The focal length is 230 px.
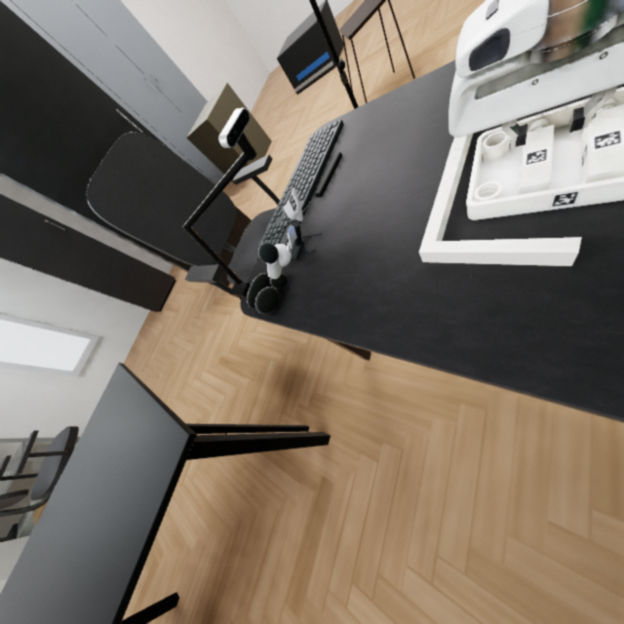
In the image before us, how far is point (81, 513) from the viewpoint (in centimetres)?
72.9

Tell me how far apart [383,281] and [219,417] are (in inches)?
64.13

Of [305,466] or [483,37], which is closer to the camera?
[483,37]

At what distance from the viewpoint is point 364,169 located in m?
0.566

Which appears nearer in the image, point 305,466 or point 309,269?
point 309,269

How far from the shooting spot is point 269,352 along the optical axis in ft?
5.149

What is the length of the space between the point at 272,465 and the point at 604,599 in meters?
1.153

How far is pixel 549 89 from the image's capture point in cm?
24.2

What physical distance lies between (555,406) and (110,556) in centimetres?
132.0

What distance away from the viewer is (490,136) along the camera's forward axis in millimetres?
368

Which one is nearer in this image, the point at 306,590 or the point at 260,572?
the point at 306,590

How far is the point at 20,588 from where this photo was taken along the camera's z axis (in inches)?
30.40

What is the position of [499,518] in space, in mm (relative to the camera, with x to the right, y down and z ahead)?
(584, 641, 716)

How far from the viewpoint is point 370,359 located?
1.143 meters

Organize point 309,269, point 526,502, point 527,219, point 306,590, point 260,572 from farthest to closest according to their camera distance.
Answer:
point 260,572 > point 306,590 > point 526,502 > point 309,269 > point 527,219

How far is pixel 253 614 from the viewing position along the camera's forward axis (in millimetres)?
1015

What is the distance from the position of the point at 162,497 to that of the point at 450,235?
2.694 feet

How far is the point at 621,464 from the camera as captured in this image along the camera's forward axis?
62.8 cm

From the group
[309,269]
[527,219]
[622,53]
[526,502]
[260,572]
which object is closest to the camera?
[622,53]

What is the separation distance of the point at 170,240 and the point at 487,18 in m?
1.230

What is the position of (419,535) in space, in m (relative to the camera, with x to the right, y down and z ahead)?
(0.376, 0.782, 0.804)

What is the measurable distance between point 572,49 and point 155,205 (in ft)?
4.292

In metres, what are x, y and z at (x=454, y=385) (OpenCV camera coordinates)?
(0.563, 0.290, 0.908)
